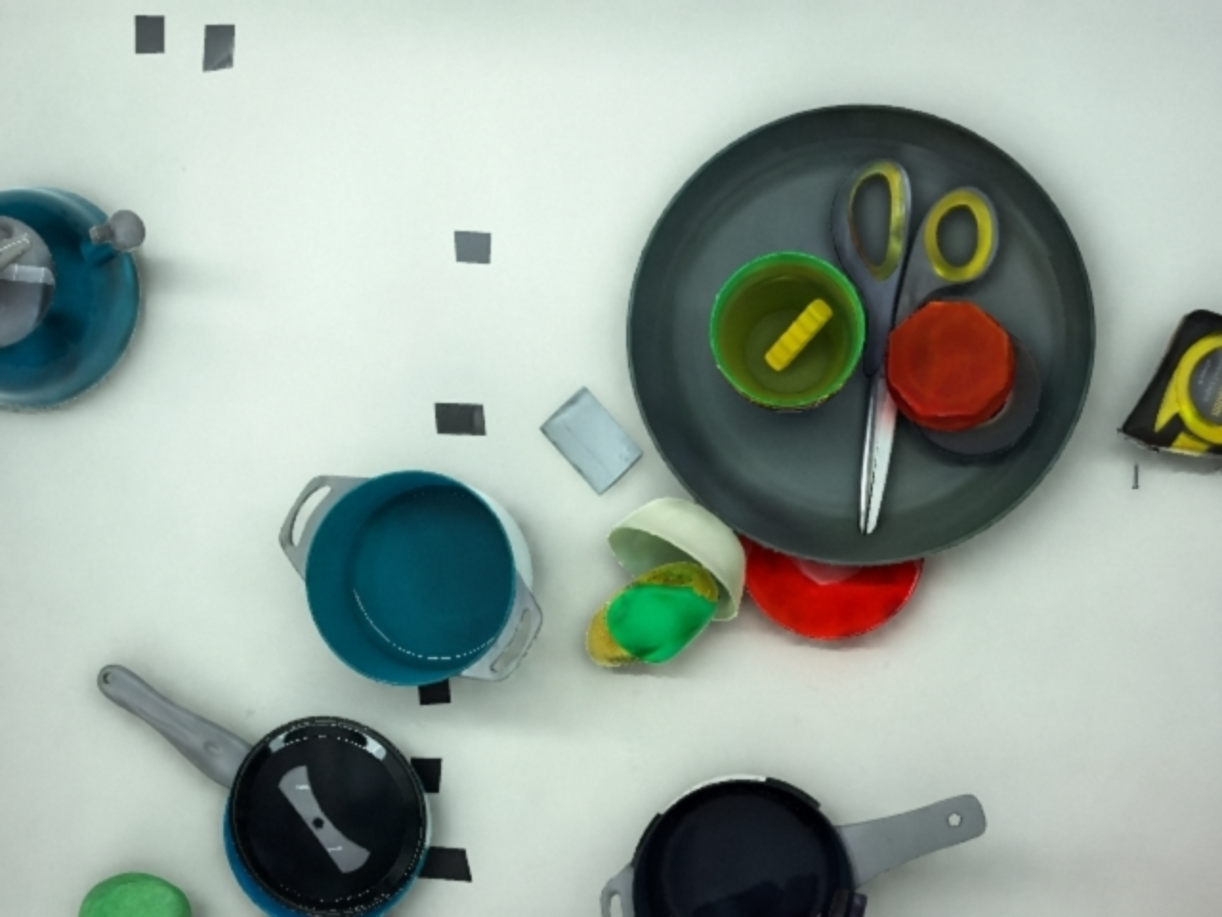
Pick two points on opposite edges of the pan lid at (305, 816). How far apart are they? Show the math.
Physical size ≈ 11.2 cm
Edge pixels: (229, 816), (427, 816)
Size in the image = 427 − 229 = 198 px
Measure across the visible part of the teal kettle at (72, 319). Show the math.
Physical size ≈ 11.7 cm
Edge pixels: (72, 193), (72, 399)
Size in the image = 399 − 193 = 206 px
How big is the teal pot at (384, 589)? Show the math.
Physical size ≈ 12.3 cm
Edge pixels: (305, 583), (532, 572)
Size in the image = √((532 − 305)² + (583 − 572)²) = 227 px
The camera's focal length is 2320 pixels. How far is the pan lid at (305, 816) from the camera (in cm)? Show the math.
Distance = focal length × physical size ÷ size in the image = 2320 × 11.2 ÷ 198 = 131.2 cm
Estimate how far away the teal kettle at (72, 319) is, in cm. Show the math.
Distance = focal length × physical size ÷ size in the image = 2320 × 11.7 ÷ 206 = 131.8 cm
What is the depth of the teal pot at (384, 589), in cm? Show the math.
Distance = focal length × physical size ÷ size in the image = 2320 × 12.3 ÷ 227 = 125.7 cm
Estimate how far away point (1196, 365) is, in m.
1.212
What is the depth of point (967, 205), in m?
1.258
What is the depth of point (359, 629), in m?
1.296
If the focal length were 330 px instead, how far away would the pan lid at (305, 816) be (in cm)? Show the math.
Distance = focal length × physical size ÷ size in the image = 330 × 11.2 ÷ 198 = 18.7 cm
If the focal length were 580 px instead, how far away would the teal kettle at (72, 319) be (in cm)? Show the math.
Distance = focal length × physical size ÷ size in the image = 580 × 11.7 ÷ 206 = 32.9 cm
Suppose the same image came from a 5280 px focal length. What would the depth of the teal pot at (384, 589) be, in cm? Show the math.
Distance = focal length × physical size ÷ size in the image = 5280 × 12.3 ÷ 227 = 286.1 cm
